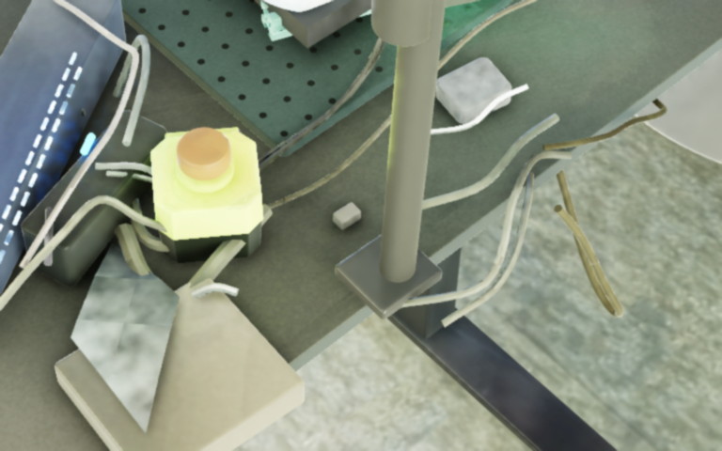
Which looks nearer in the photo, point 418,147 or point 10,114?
point 418,147

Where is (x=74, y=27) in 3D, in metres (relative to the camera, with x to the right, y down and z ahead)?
(-0.225, -0.155, 1.293)

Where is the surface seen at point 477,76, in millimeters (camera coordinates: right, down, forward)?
(93, -120, 1324)

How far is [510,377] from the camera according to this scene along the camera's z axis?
2008mm

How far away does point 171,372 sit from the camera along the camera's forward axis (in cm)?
115.1

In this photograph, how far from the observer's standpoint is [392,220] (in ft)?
3.799

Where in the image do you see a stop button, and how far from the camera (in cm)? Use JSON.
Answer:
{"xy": [204, 210], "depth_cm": 118.5}

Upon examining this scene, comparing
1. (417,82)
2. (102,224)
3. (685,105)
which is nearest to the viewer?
(417,82)

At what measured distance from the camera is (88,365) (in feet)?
3.788

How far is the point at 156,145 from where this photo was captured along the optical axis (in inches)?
49.27

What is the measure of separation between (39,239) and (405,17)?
330 mm

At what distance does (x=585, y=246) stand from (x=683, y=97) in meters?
1.093

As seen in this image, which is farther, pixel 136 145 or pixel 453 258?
pixel 453 258

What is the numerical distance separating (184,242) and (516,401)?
2.823ft

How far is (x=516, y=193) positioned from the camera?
1.232 m

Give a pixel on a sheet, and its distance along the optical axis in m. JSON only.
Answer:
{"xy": [130, 339], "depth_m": 1.165}

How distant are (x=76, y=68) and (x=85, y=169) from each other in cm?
12.7

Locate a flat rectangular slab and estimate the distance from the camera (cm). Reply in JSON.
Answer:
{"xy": [246, 381], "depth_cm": 114.7}

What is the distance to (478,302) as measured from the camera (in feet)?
3.929

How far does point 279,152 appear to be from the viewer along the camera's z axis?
127.4 centimetres
